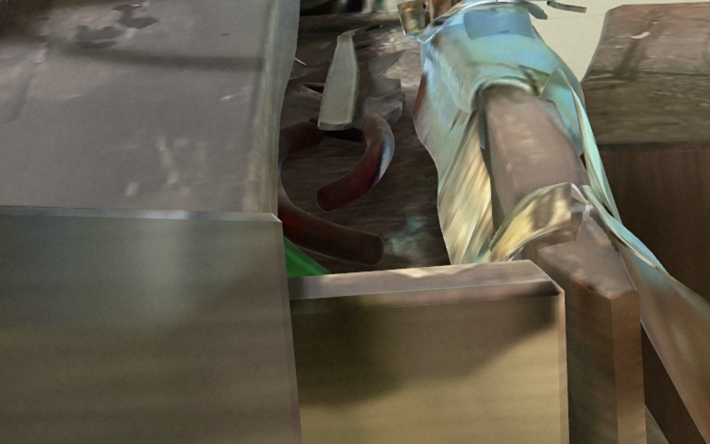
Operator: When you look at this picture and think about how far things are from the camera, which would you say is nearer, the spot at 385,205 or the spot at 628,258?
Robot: spot at 628,258
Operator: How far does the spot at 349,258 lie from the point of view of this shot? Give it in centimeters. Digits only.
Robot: 63.5
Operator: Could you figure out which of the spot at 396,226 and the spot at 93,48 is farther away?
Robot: spot at 396,226
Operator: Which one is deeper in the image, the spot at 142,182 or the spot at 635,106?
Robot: spot at 635,106
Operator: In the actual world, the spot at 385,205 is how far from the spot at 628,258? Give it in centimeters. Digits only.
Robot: 20.1
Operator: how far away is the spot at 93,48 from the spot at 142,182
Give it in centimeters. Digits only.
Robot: 10.4
